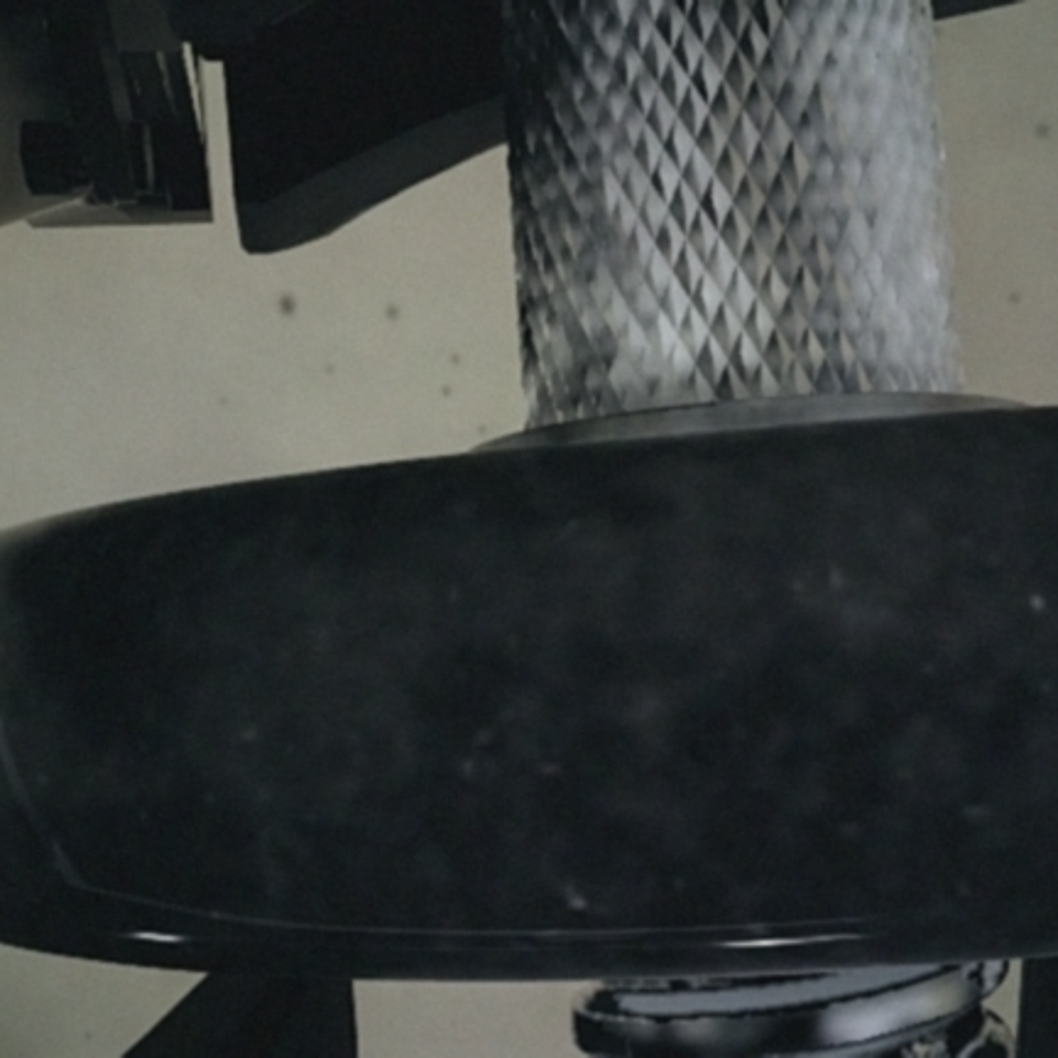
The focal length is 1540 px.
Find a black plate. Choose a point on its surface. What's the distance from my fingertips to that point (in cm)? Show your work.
Where the fingertips would meet: pixel (687, 995), depth: about 12.2 cm
Black plate: pixel (331, 669), depth: about 4.5 cm
Forward = object depth - fingertip depth = 4.5 - 12.2 = -7.7 cm
Right of the fingertips: about -1.4 cm
Down from the fingertips: about -3.3 cm
Total distance = sqrt(forward^2 + right^2 + down^2) = sqrt((-7.7)^2 + (-1.4)^2 + (-3.3)^2) = 8.5 cm
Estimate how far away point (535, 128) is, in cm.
8.3
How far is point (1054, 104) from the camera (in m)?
0.20
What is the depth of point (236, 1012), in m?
0.10
